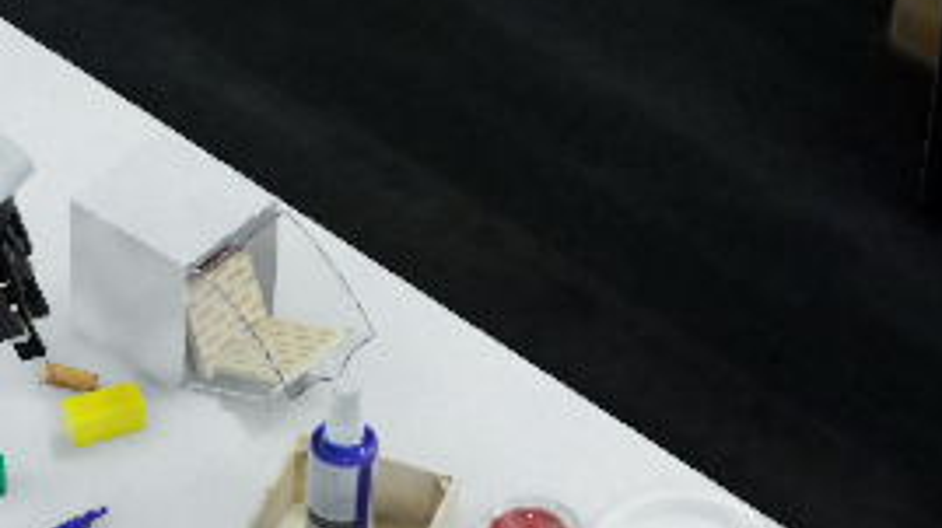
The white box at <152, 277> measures 0.17 m across.
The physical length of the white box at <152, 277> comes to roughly 0.25 m.
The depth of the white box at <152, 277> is 2.98 m.
